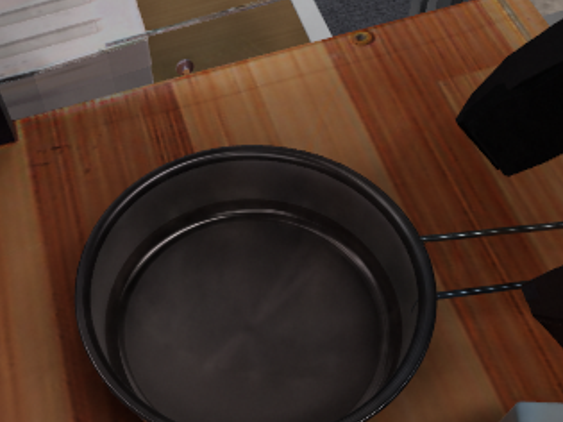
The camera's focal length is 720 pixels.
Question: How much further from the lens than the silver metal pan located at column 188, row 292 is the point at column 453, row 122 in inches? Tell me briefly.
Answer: The point at column 453, row 122 is farther by 1.7 inches.

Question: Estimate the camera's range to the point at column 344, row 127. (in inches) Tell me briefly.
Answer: 10.9 inches, roughly.

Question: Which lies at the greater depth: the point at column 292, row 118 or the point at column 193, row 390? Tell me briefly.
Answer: The point at column 292, row 118, by depth.

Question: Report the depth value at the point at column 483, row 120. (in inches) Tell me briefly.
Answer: Looks like 7.2 inches.

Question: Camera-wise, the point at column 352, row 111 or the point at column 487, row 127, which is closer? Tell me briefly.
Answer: The point at column 487, row 127, by the look of it.

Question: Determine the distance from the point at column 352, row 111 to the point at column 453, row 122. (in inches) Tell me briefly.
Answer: My estimate is 1.3 inches.

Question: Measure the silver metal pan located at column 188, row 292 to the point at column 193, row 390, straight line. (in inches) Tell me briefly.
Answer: Just about 1.3 inches.

